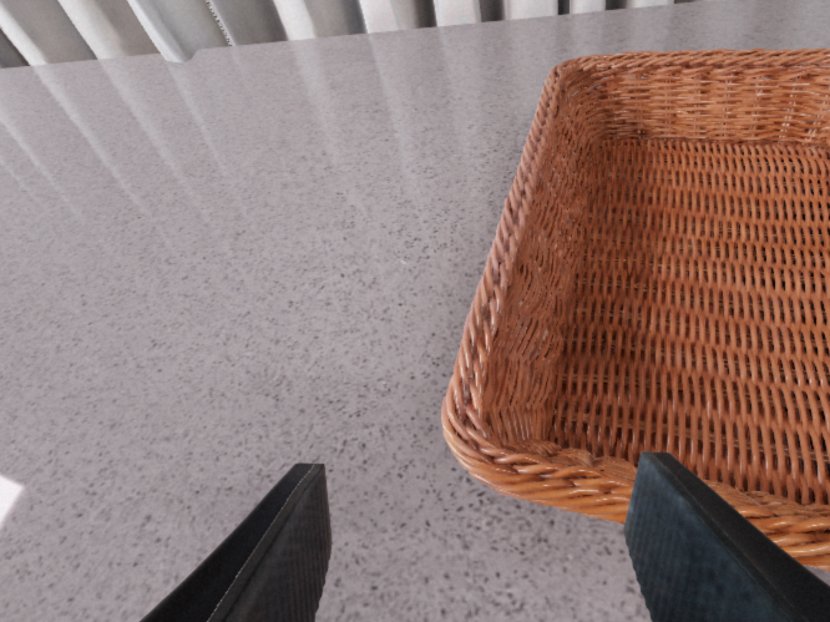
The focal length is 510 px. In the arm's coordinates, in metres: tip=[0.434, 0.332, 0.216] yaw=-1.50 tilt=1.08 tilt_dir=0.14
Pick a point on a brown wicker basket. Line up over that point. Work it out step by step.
Brown wicker basket: at (622, 232)
Spot straight below the gripper: (519, 621)
Offset right in the picture ≈ 0.087 m
Offset up in the picture ≈ 0.211 m
Picture right, in the arm's axes = (cos(yaw), sin(yaw)) = (cos(-1.50), sin(-1.50)) = (0.071, -0.997)
Picture up, in the arm's axes = (-sin(yaw), cos(yaw)) = (0.997, 0.071)
Move = offset right × picture right + offset up × picture up = 0.087 × (0.071, -0.997) + 0.211 × (0.997, 0.071) = (0.217, -0.072) m
Target = tip + move = (0.434, 0.332) + (0.217, -0.072) = (0.651, 0.260) m
Distance to move = √(0.217² + (-0.072)²) = 0.229 m
Already lined up (within 0.02 m)? 0.229 ≥ 0.02, so no
